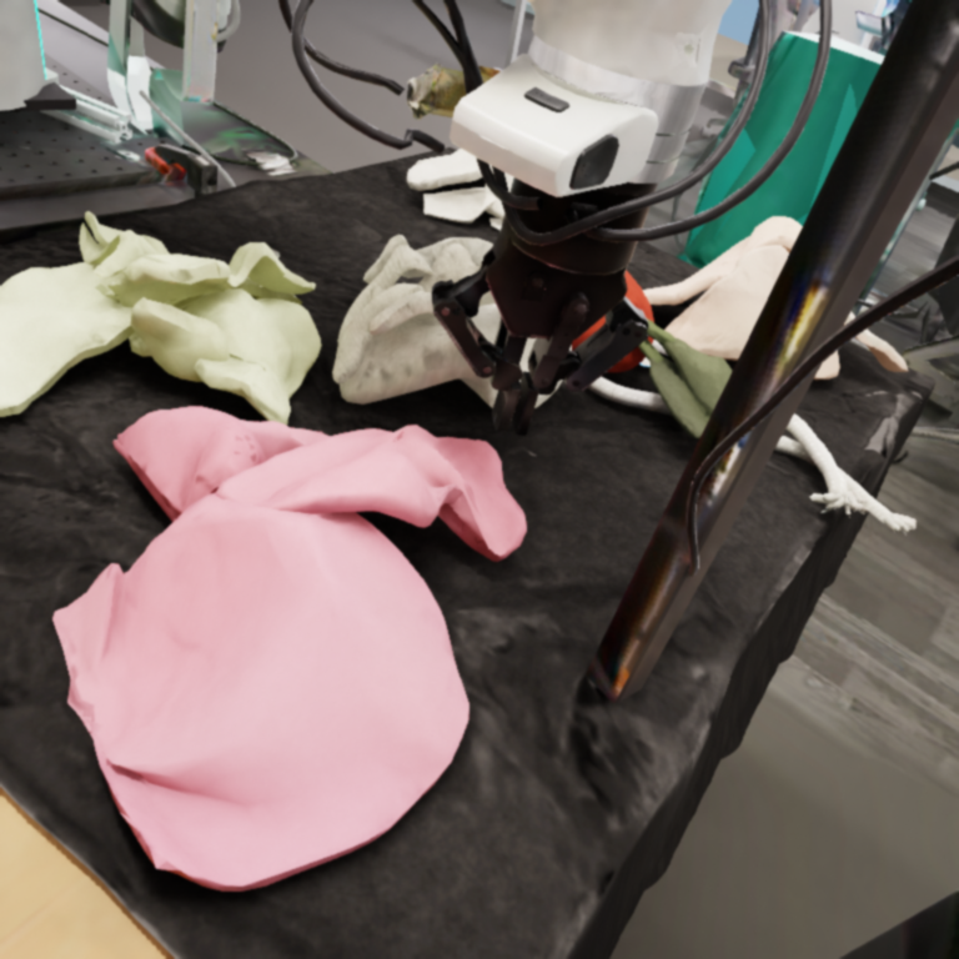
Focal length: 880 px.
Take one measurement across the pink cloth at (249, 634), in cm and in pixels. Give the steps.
Real size ~ 18.5 cm
Edges: (91, 586), (468, 701)
Size in pixels = sqrt((468 - 91)**2 + (701 - 586)**2) = 394 px
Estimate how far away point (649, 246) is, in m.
0.980
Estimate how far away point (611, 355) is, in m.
0.524
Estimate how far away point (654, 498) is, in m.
0.611
